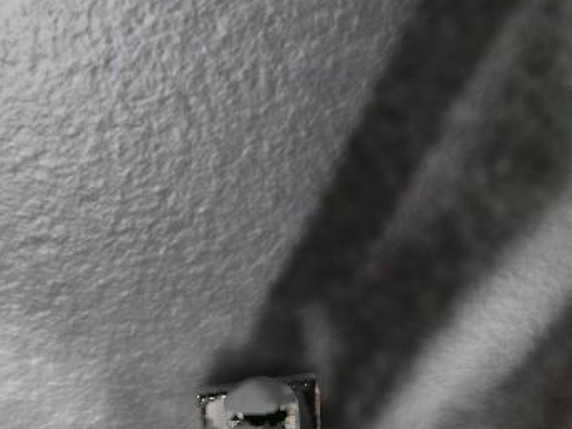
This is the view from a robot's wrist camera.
Q1. What's the depth to the spot at (254, 143)?
a: 0.111 metres
b: 0.056 metres
c: 0.028 metres
A1. a: 0.111 metres

Q2. which of the spot at (38, 103) and the spot at (130, 414) does the camera see from farther away
a: the spot at (38, 103)
b: the spot at (130, 414)
A2. b: the spot at (130, 414)

Q3. Estimate how far from the lens the spot at (176, 17) is.
a: 0.156 metres
b: 0.044 metres
c: 0.067 metres
d: 0.103 metres
A3. d: 0.103 metres

Q4. Going by depth from the camera, is the spot at (96, 128) the nearer one relative to the spot at (529, 423)?
a: Yes
b: No
A4. a: Yes

Q5. How far into the scene is the spot at (27, 426), counting from the camera?
a: 0.073 metres
b: 0.128 metres
c: 0.042 metres
d: 0.024 metres
A5. b: 0.128 metres

Q6. How far would I have to move to get from the spot at (176, 17) to the spot at (27, 426) in a straight line?
a: 0.026 metres
b: 0.052 metres
c: 0.106 metres
A6. b: 0.052 metres

